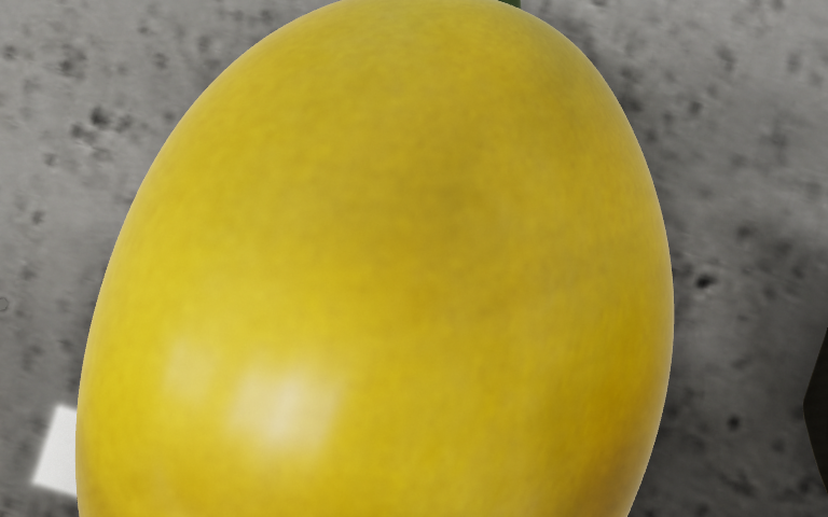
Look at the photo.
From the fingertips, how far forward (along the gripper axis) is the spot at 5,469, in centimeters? Approx. 1.7 centimeters.
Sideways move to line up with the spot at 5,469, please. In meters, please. From here, 0.057 meters left.
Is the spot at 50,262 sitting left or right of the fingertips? Left!
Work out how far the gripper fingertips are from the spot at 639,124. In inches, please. Close to 2.4 inches.
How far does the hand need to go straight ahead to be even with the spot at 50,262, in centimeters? Roughly 3.6 centimeters.
